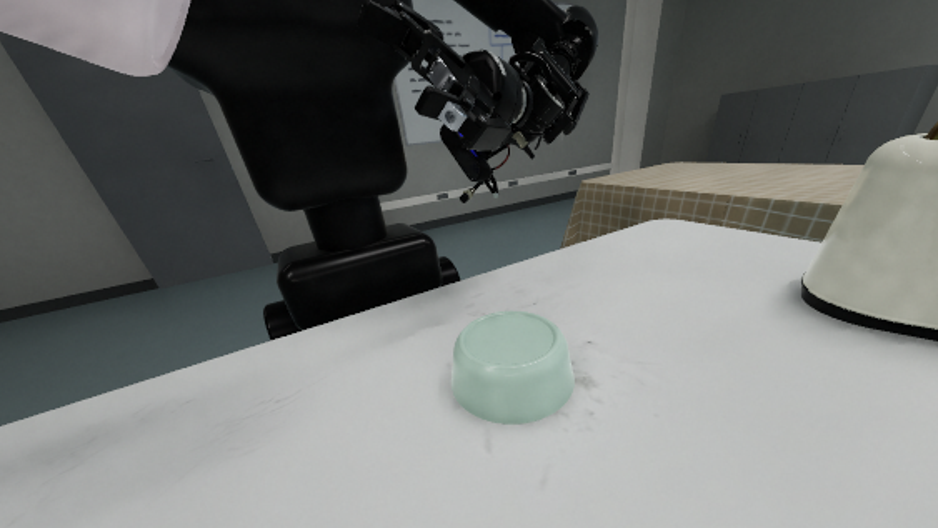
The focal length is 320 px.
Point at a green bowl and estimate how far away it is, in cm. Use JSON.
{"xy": [523, 372], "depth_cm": 24.0}
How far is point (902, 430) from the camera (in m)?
0.216
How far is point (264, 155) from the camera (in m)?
0.408
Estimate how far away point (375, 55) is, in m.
0.417
